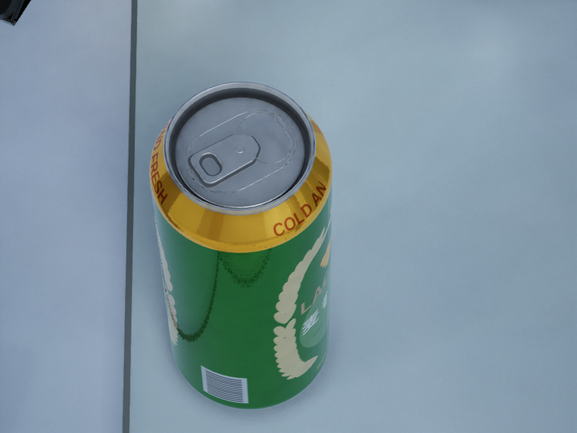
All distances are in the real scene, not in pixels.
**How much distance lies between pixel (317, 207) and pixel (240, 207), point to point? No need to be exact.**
~0.03 metres

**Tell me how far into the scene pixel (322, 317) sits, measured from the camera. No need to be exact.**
~0.87 metres

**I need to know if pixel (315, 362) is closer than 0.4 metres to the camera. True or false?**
false

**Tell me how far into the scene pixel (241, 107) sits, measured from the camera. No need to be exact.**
~0.80 metres

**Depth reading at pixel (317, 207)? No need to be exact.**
~0.79 metres

